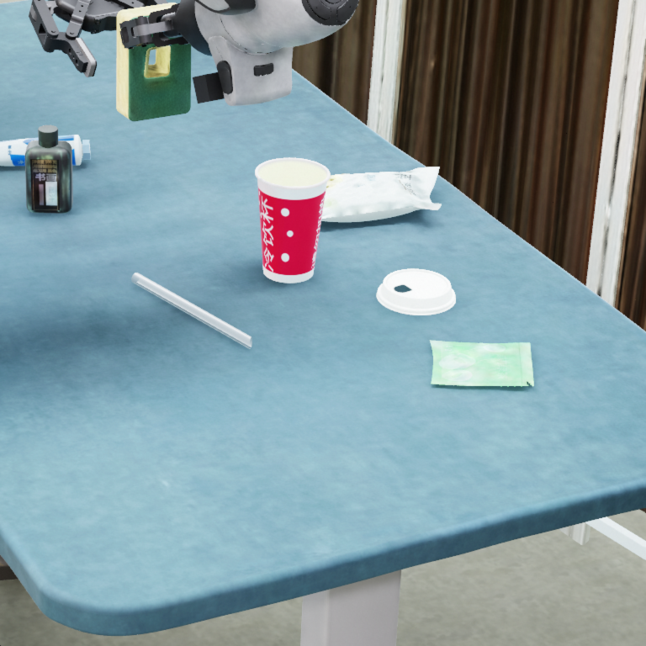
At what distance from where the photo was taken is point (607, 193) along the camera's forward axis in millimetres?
2876

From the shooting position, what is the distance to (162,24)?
2022 mm

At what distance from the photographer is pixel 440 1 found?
10.133 ft

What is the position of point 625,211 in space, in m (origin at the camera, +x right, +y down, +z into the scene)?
(0.405, -0.149, 2.864)

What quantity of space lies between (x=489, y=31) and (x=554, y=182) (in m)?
0.236

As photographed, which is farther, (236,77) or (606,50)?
(606,50)

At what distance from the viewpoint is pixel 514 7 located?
2.954m

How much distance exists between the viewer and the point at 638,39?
9.040 ft

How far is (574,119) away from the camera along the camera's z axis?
9.538 feet

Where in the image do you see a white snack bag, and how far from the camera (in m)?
(353, 203), 2.281 m

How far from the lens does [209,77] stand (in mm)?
1974

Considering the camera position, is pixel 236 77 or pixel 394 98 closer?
pixel 236 77

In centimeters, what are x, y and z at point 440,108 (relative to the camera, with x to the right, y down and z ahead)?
(17.3, -31.5, 314.7)

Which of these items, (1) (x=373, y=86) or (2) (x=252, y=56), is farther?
(1) (x=373, y=86)

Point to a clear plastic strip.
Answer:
(225, 326)

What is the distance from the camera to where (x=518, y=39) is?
2965 mm

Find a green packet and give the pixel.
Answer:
(479, 371)

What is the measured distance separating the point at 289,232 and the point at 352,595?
380 mm

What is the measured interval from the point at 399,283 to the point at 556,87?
866 millimetres

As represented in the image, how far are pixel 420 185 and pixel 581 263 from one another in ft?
2.214

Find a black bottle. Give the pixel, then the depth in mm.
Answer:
(45, 187), 2269 mm
